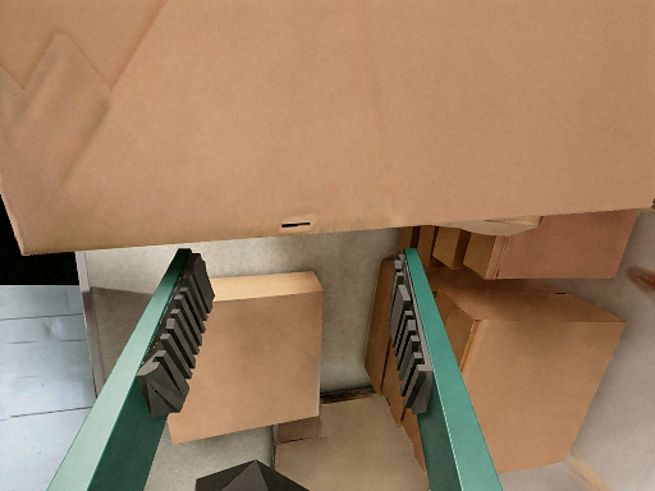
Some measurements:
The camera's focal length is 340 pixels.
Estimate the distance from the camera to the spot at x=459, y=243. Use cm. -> roughly 38.4 centimetres
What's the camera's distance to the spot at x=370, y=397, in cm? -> roughly 60.3 centimetres
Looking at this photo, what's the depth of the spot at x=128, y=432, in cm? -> roughly 7.9 centimetres
